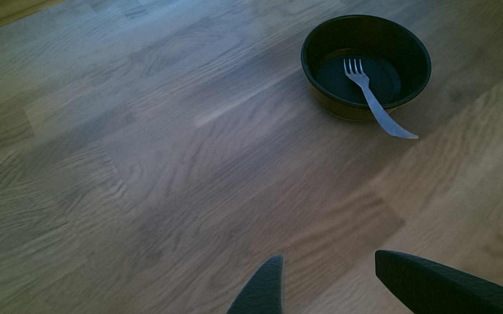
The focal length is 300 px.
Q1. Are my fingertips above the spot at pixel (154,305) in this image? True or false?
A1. True.

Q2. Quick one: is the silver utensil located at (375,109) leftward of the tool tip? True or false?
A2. False.

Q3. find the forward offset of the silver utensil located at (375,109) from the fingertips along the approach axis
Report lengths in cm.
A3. 12.6cm.

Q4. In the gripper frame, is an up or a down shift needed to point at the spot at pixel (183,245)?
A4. Down.

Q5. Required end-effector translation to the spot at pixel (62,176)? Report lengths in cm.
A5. Left 22.5cm, up 2.8cm and forward 16.0cm.

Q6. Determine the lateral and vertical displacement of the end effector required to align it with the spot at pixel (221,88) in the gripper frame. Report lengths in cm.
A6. Left 7.2cm and up 12.5cm.

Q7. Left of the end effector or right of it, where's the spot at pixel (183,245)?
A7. Left.

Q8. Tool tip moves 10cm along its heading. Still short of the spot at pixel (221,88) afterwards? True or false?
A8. True.

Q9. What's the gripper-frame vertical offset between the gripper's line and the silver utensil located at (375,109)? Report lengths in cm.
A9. Up 9.0cm.

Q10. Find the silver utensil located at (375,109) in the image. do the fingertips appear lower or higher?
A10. Lower.

